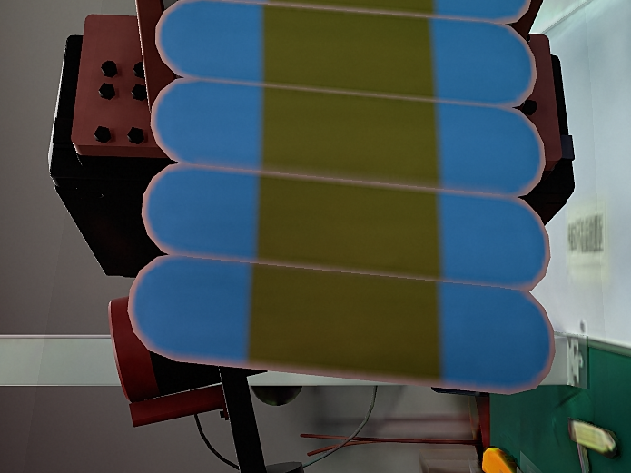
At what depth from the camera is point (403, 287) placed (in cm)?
12.1

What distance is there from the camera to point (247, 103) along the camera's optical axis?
0.129m

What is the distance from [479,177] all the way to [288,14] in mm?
42

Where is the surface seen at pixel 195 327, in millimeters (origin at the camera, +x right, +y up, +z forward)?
(-17, -13, 116)

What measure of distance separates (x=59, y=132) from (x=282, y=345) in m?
0.119

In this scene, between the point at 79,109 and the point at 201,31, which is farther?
the point at 79,109

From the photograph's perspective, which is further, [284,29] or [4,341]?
[4,341]

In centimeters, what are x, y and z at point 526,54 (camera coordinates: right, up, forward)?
(3.5, 3.0, 13.6)

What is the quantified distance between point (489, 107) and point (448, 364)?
43 millimetres

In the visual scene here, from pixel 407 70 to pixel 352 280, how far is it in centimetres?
3.7

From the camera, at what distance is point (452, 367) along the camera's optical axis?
0.385 ft

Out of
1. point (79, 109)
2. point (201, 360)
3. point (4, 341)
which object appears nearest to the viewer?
point (201, 360)

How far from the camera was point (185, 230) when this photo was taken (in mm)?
121

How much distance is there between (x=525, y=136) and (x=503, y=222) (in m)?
0.016

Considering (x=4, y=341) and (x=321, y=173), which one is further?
(x=4, y=341)

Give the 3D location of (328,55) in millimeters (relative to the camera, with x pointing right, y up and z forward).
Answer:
(2, 30, 133)

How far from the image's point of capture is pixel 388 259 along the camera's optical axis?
12.2 cm

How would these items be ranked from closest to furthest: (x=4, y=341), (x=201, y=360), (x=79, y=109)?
(x=201, y=360) < (x=79, y=109) < (x=4, y=341)

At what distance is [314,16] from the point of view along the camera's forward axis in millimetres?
135

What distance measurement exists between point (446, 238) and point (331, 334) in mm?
23

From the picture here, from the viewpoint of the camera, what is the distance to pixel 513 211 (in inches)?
4.98

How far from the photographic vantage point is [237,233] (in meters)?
0.121

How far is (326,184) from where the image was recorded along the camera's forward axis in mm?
126
